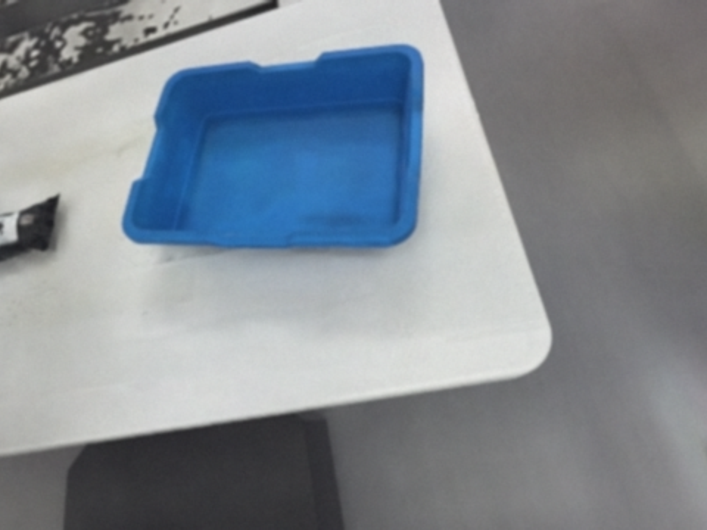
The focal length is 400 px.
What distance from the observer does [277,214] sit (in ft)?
1.557

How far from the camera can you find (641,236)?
1118 millimetres

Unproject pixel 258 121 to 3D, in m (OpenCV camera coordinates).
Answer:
(-0.129, -0.194, 0.531)

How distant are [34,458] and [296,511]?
38.76 inches

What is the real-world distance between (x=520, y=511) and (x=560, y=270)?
2.025ft

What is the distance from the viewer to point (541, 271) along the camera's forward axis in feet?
3.716

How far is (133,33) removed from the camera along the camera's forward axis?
1.876 metres

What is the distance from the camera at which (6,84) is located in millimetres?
1933

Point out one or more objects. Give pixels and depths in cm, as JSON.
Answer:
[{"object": "blue bin", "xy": [332, 127], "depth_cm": 50.5}, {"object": "black packet", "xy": [5, 231], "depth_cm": 50.7}]

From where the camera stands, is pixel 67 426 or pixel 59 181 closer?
pixel 67 426

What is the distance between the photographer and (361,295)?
422 millimetres

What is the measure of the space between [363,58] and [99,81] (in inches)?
18.65

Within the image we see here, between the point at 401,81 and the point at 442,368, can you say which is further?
the point at 401,81

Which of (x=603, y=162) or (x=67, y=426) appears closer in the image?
(x=67, y=426)

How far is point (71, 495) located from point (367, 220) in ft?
3.319

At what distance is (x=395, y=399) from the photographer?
1082mm

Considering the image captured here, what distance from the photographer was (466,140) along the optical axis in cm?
46.4

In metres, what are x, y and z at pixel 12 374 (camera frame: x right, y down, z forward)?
(-0.420, 0.135, 0.467)
